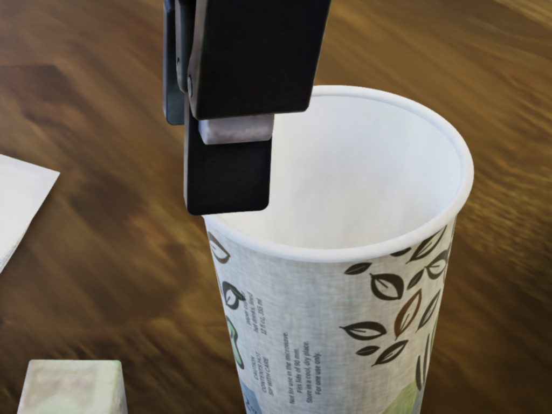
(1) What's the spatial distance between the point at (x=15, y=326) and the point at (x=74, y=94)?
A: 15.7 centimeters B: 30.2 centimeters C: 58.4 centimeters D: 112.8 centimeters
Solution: A
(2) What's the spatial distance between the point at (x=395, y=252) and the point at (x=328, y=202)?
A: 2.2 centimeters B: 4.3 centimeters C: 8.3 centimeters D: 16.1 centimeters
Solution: C
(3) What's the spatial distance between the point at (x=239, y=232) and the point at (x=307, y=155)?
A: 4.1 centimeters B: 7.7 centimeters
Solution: B
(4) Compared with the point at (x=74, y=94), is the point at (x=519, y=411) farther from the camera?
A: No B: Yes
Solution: A
